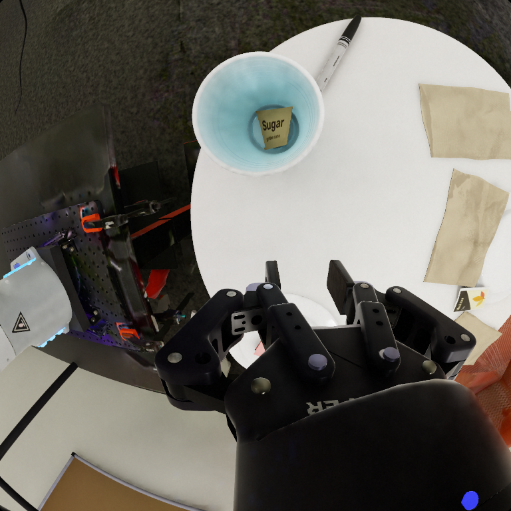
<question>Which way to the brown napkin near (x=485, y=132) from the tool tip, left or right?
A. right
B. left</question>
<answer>A</answer>
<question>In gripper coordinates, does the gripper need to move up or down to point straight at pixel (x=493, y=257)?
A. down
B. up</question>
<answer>A</answer>
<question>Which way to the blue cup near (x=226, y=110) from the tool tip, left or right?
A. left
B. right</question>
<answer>A</answer>
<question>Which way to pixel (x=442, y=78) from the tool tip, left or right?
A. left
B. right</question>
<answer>B</answer>
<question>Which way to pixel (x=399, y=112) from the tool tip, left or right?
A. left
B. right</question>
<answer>B</answer>
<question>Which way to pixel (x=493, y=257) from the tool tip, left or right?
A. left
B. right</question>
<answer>B</answer>
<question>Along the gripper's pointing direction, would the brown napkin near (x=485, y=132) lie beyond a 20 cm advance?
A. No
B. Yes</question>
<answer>A</answer>
